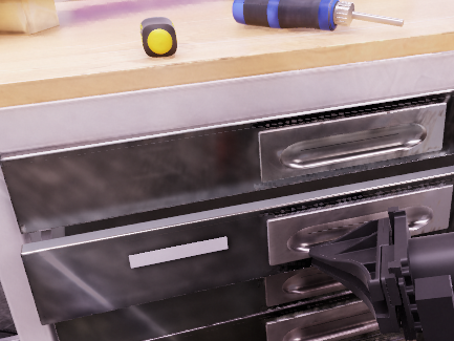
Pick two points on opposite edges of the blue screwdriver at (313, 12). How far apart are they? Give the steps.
Real size ~ 15.5 cm
Opposite edges: (231, 9), (379, 15)
Size in pixels = sqrt((379 - 231)**2 + (15 - 9)**2) = 148 px
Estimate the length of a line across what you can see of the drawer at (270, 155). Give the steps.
Real size ~ 7.4 cm
Opposite edges: (264, 115), (275, 187)
Size in pixels = sqrt((275 - 264)**2 + (187 - 115)**2) = 73 px
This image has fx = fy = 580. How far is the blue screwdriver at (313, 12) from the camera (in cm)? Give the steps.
Depth = focal length * real size / size in pixels = 580 * 15.5 / 148 = 60.7 cm
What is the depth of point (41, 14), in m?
0.65
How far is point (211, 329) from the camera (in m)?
0.64
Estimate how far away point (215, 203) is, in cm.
72.4
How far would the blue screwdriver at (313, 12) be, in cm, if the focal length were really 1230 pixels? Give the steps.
Depth = focal length * real size / size in pixels = 1230 * 15.5 / 148 = 128.8 cm
